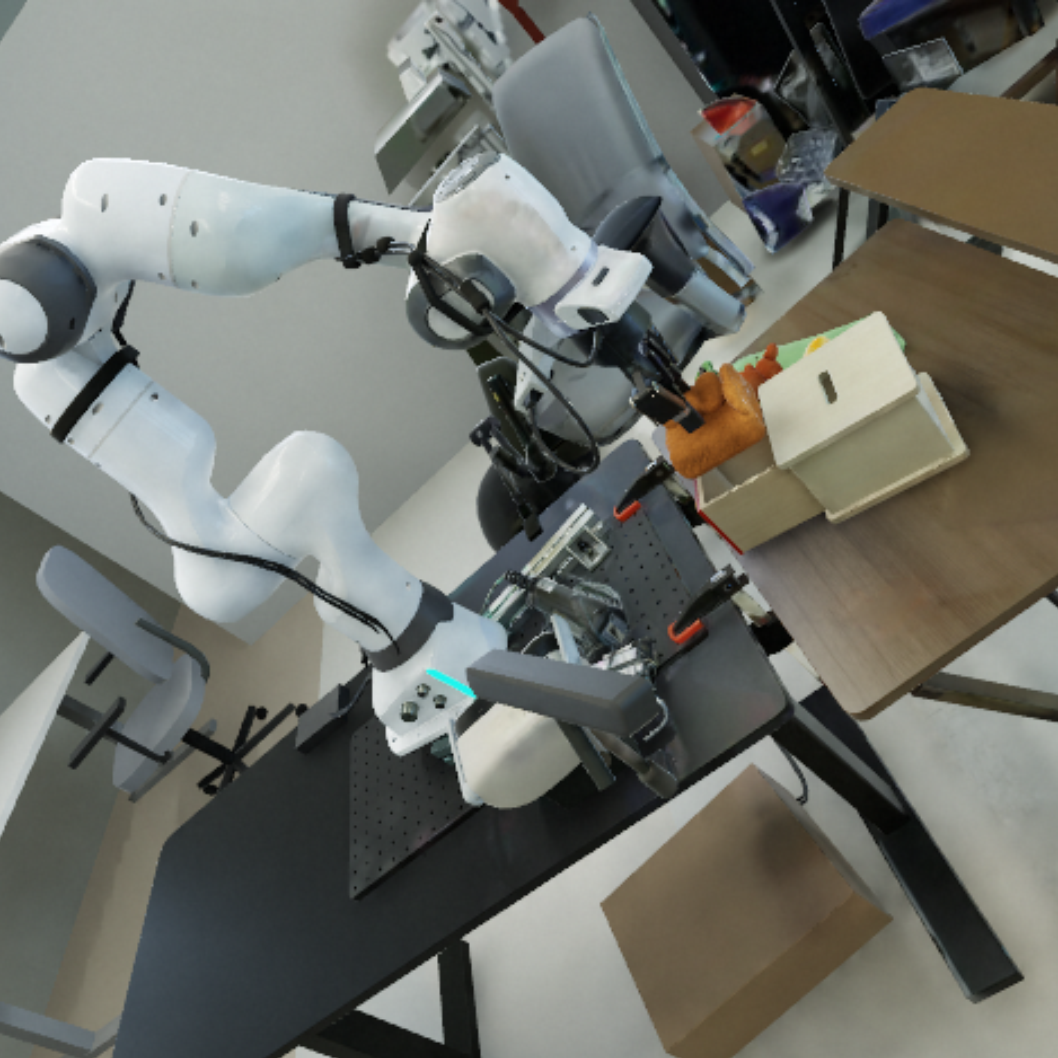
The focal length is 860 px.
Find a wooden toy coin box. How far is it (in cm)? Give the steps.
Position in the image: (849, 456)
Opposite edges: (695, 503), (931, 379)
Span in pixels = √((931 − 695)² + (503 − 379)²) = 267 px
Real span ≈ 29.2 cm
Distance from the camera = focal length × real span ÷ span in pixels = 860 × 29.2 ÷ 267 = 94.1 cm
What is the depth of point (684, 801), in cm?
178.5
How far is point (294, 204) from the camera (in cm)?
82.8
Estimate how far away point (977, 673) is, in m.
1.485
